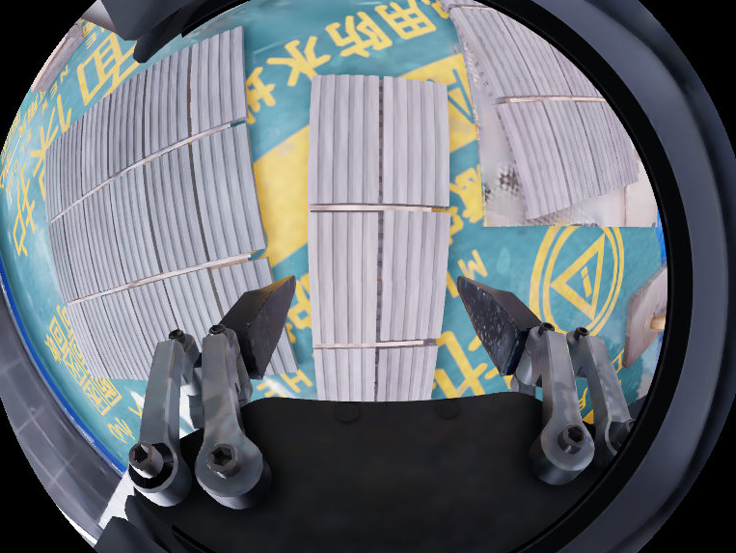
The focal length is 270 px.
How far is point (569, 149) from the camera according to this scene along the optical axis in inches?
6.60

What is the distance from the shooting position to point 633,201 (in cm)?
19.9

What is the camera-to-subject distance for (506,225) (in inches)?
7.56

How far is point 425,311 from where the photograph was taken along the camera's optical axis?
0.19 meters

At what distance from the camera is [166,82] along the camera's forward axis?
135mm

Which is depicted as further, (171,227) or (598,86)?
(171,227)

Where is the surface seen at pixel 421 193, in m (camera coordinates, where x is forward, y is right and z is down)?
(0.171, 0.036, -0.056)

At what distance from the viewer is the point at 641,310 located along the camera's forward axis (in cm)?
23.0

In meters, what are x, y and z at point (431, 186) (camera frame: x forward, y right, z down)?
(0.171, 0.043, -0.061)

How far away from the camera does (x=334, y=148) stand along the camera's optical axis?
160mm

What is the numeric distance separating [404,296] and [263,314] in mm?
118

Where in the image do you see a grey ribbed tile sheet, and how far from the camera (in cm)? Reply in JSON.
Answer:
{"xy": [102, 187], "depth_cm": 15.2}

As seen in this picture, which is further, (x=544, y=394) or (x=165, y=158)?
(x=165, y=158)

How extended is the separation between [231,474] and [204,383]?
21 millimetres

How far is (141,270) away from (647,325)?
63.0 cm

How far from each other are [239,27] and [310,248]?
0.660ft

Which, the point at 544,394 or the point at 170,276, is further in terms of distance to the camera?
the point at 170,276

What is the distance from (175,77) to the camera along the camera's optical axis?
0.14m
